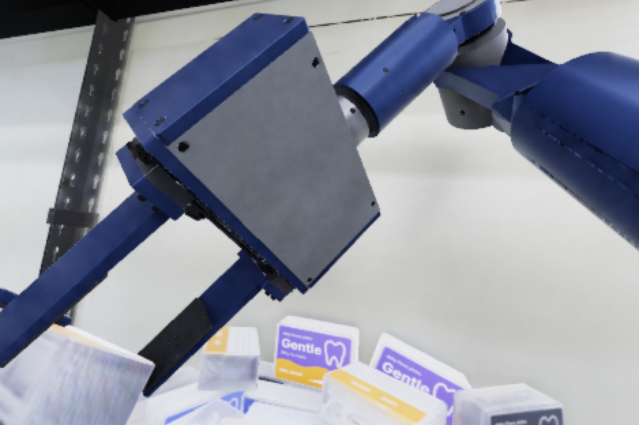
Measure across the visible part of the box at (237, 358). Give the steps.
True size ≈ 5.7 cm
Endpoints: (200, 358), (260, 358)
Size in the image = 260 - 200 = 60 px
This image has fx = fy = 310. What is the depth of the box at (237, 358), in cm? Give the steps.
Depth = focal length × true size / size in the image = 310 × 5.7 / 60 = 29.4 cm
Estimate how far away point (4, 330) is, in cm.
12.7
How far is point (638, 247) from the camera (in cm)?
11.0
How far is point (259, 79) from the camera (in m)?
0.126
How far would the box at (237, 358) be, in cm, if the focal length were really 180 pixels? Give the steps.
Depth = focal length × true size / size in the image = 180 × 5.7 / 60 = 17.1 cm
